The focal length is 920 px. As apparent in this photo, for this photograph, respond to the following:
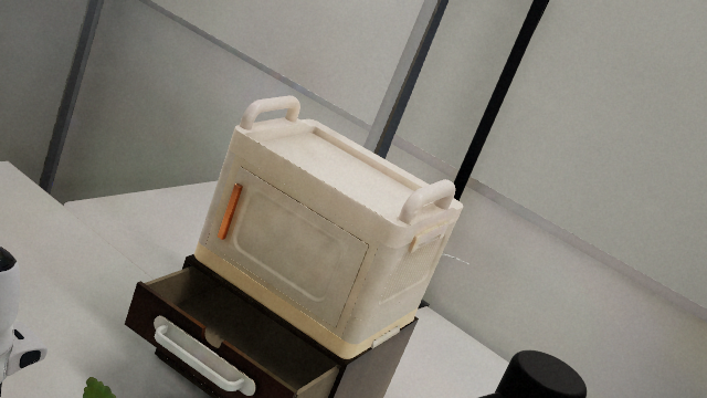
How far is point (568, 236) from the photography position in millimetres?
2056

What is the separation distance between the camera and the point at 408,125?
223.4 centimetres

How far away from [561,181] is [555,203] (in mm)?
53

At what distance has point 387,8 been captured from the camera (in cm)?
220.5

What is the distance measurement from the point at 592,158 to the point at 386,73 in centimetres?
54.0

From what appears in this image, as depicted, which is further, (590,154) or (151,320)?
(590,154)

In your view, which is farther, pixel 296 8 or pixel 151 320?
pixel 296 8

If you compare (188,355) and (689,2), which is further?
(689,2)

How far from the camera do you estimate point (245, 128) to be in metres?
1.516

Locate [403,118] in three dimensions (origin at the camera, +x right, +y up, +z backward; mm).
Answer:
(122, 194, -2238)

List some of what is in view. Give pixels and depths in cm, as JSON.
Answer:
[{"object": "cream container", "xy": [316, 228], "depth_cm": 145.2}]

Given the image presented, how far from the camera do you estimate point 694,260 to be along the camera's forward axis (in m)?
1.920

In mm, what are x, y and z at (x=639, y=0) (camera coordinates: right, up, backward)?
(588, 408, -1904)

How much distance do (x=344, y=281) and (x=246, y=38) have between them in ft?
3.870

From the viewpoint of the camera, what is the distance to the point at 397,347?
1660 millimetres

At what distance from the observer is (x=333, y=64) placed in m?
2.311

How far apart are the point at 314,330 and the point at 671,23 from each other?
98.7cm

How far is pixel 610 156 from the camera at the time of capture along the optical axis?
1.982m
